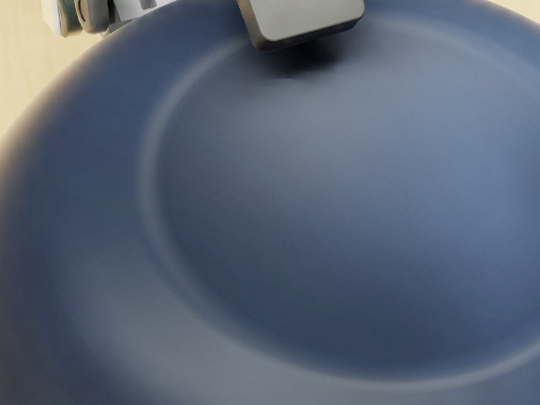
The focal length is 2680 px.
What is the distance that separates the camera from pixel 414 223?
0.495 metres

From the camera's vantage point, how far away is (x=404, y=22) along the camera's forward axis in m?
0.526

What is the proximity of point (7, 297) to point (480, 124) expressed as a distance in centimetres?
9.6

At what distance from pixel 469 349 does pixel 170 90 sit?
0.257ft

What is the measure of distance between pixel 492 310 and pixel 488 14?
0.076 m

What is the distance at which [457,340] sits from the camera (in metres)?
0.479

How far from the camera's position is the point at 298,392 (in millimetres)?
469

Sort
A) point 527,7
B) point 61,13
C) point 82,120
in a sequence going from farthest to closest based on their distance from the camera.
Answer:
point 527,7
point 61,13
point 82,120

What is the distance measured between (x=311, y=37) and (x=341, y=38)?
0.046ft

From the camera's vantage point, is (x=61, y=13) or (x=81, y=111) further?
(x=61, y=13)

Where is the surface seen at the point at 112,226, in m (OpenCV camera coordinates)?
(-0.029, 0.004, 0.488)

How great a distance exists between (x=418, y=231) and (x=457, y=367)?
0.104ft

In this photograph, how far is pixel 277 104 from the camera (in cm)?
51.0

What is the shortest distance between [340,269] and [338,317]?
0.011 m

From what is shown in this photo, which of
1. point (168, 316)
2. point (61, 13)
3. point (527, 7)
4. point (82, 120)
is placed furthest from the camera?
point (527, 7)

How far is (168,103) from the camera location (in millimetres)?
506

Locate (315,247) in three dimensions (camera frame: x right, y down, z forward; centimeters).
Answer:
(0.8, 0.8, 48.9)

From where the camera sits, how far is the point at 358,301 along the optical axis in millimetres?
482

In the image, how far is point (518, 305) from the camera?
486 mm

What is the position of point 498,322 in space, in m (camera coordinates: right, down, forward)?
(0.041, 0.022, 0.483)

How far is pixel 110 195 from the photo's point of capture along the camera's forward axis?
49.3cm

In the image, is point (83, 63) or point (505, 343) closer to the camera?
point (505, 343)

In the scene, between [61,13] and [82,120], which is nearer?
[82,120]
